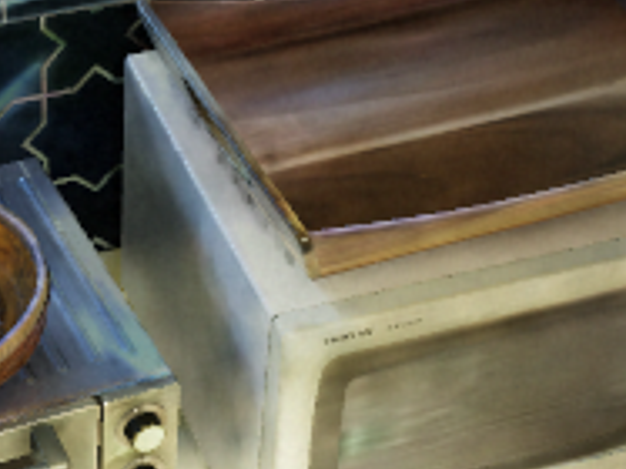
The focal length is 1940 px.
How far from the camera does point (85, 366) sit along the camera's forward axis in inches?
60.33

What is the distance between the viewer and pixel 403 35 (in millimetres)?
1817

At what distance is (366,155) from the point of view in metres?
1.674

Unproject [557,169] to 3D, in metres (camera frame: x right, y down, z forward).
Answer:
(0.210, -0.056, 1.680)

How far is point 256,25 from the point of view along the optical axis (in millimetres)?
1782

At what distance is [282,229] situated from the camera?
154.0 cm

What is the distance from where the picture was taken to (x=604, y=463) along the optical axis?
5.824ft

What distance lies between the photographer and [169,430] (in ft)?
5.122

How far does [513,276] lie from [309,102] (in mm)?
270

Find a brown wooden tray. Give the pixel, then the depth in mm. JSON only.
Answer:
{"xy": [523, 128], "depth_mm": 1720}

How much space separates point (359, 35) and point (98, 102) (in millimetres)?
273

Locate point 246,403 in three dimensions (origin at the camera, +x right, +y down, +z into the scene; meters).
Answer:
(-0.056, 0.142, 1.627)

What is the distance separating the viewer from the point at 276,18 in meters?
1.788

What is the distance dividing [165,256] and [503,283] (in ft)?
1.163
